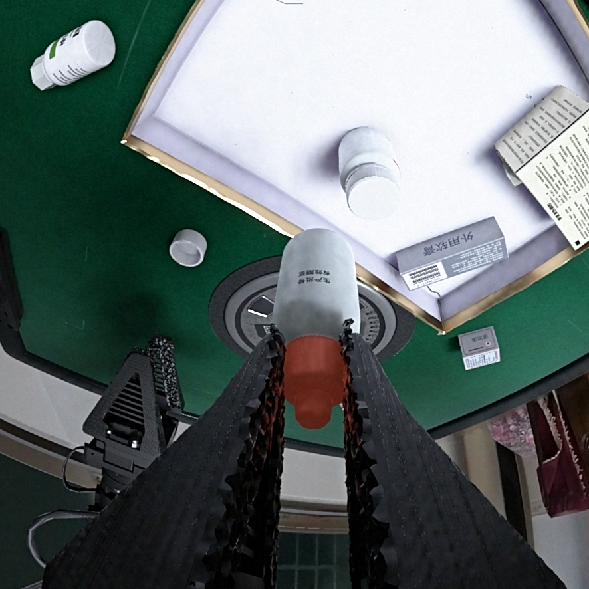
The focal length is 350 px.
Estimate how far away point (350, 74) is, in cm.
17.7
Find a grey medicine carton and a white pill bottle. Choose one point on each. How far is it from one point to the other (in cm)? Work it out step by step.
Grey medicine carton: at (437, 262), depth: about 26.2 cm
White pill bottle: at (66, 57), depth: about 12.5 cm
Gap across the image: about 26.3 cm
Depth gap = 26.2 - 12.5 = 13.7 cm
Total distance = sqrt(gap across the image^2 + depth gap^2) = sqrt(26.3^2 + 13.7^2) = 29.7 cm
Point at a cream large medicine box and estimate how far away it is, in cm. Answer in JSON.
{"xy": [578, 164], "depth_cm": 16.9}
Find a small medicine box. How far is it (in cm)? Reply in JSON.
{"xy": [478, 341], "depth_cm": 37.9}
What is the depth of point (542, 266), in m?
0.255
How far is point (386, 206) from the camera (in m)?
0.181
